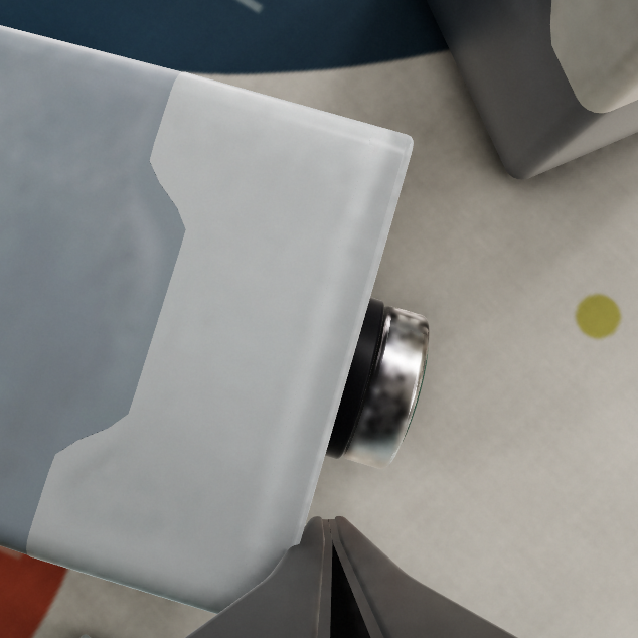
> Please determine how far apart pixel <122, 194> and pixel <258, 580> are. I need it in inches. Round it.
2 in.
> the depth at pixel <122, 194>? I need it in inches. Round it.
3 in.
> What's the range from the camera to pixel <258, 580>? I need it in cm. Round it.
8 cm.
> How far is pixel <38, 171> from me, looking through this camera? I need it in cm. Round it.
8 cm.
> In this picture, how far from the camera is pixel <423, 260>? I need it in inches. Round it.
6 in.
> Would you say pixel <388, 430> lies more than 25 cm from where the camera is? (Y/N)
N.
